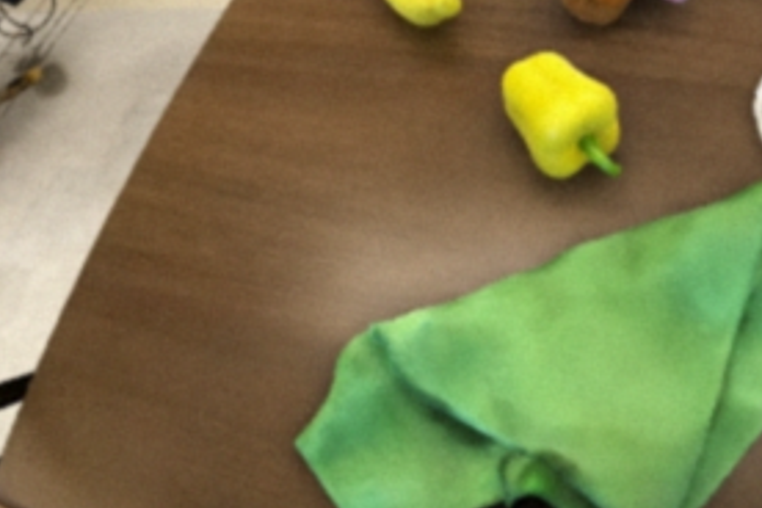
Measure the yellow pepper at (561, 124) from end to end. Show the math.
True size ≈ 6.0 cm
Opposite edges: (557, 55), (564, 176)
Size in pixels = √((564 − 557)² + (176 − 55)²) = 121 px
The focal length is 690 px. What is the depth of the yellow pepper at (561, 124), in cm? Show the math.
Distance from the camera = focal length × true size / size in pixels = 690 × 6.0 / 121 = 34.2 cm
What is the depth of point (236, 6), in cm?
45.0
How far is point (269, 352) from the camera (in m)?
0.301
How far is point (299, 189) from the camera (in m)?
0.354
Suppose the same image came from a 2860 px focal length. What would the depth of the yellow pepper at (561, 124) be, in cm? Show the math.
Distance from the camera = focal length × true size / size in pixels = 2860 × 6.0 / 121 = 141.8 cm
